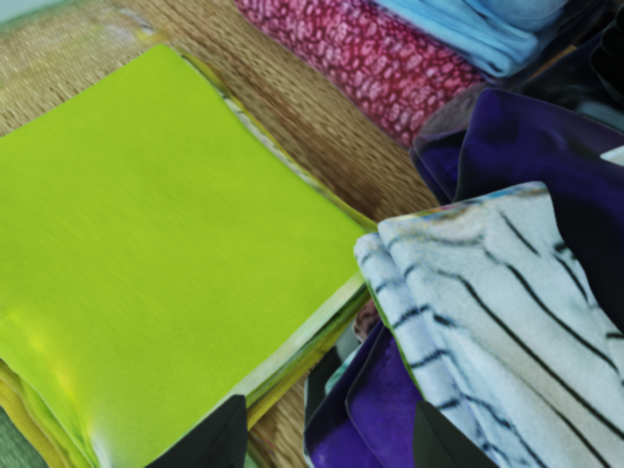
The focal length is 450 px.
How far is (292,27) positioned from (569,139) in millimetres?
282

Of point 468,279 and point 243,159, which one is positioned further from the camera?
point 243,159

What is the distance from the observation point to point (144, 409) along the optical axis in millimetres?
257

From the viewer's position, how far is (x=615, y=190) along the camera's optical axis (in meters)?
0.224

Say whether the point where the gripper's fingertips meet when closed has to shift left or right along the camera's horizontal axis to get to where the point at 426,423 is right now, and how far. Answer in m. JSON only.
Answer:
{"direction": "right", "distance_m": 0.020}

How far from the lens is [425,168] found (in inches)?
13.84

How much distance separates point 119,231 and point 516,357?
0.866 feet

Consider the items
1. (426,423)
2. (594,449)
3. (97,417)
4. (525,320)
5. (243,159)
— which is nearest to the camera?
(426,423)

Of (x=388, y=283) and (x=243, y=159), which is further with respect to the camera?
(x=243, y=159)

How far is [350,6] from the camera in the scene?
406mm

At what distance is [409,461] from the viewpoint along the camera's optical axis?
0.184 metres

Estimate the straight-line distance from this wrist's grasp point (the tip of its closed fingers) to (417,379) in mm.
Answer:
101

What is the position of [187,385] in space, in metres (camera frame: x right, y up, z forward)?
(-0.073, -0.089, 0.266)

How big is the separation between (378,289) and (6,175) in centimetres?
29.4

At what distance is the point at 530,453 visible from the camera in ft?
0.556

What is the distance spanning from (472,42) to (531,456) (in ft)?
1.000

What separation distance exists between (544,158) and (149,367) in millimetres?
261

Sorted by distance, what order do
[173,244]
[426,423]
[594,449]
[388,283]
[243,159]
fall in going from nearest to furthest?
[426,423]
[594,449]
[388,283]
[173,244]
[243,159]

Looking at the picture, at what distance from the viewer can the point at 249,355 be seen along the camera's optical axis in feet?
0.909

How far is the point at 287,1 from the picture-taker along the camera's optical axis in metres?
0.432

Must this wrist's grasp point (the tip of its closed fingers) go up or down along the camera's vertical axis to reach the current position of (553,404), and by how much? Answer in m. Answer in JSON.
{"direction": "down", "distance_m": 0.021}

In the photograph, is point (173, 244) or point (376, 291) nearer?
point (376, 291)

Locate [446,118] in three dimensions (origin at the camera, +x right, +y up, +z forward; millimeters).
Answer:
(107, 92, 361)

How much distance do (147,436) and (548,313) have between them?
0.703ft

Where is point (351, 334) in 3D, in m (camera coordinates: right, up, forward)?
(0.027, -0.069, 0.310)

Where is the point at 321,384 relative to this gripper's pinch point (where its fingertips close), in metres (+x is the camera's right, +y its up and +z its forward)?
(0.002, -0.051, 0.179)

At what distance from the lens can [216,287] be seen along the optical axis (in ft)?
1.007
